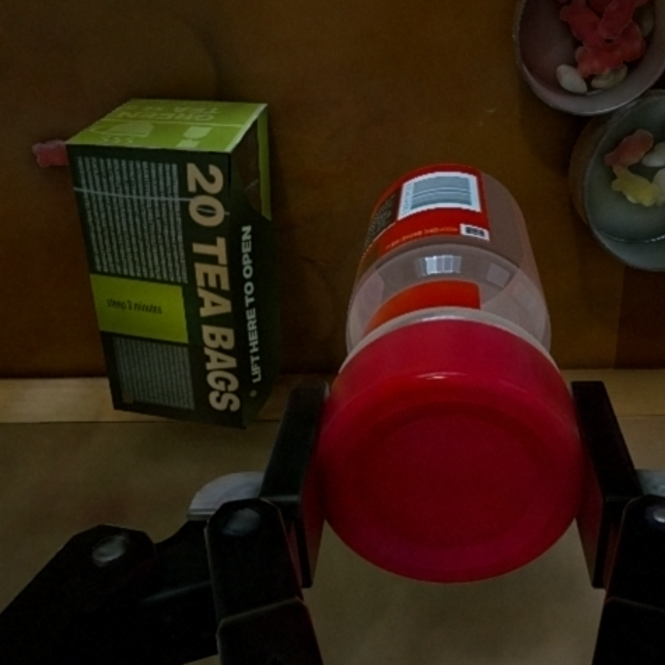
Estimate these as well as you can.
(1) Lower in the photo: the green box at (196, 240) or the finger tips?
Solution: the finger tips
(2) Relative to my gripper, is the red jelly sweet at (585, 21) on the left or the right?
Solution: right
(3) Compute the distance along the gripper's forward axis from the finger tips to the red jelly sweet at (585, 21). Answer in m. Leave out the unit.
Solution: 0.236
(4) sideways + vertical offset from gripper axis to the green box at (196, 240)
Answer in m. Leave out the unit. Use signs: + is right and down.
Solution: [-0.106, 0.025]
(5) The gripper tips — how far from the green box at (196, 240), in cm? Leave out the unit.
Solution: 19.3
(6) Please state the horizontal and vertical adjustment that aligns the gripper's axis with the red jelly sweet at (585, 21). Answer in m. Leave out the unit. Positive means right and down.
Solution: [0.066, -0.053]
